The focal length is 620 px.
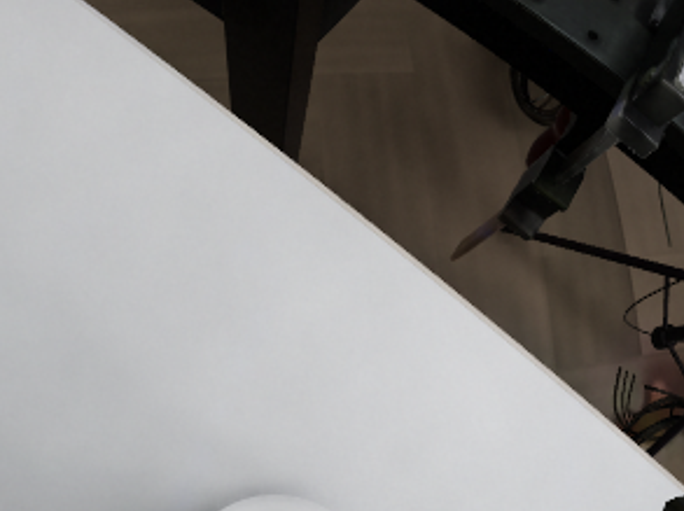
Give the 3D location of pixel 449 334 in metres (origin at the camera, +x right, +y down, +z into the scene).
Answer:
(0.043, 0.032, 0.245)

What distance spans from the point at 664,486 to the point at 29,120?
12.88 inches

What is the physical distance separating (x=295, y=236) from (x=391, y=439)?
0.089 meters

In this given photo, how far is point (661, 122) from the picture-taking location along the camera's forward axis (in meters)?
0.210

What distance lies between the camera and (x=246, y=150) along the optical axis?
0.829 feet

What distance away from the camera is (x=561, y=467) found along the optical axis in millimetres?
238

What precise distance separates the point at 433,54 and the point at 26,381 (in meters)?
1.034

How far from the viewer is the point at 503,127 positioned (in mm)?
1094

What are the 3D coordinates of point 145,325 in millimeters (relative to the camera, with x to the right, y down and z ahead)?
(-75, 28, 230)

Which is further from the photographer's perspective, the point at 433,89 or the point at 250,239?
the point at 433,89

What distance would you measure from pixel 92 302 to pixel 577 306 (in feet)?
3.132

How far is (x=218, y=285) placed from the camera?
238mm

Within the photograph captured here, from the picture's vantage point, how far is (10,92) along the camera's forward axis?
245 millimetres

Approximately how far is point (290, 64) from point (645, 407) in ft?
2.864

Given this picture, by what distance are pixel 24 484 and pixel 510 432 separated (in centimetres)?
19.3

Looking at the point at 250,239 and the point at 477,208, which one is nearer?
the point at 250,239

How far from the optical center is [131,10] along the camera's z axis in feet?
3.478

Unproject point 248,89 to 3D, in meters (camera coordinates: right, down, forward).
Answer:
(-0.098, -0.176, 0.635)

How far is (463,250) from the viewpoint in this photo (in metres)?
0.413

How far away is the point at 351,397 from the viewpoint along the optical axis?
0.234 m
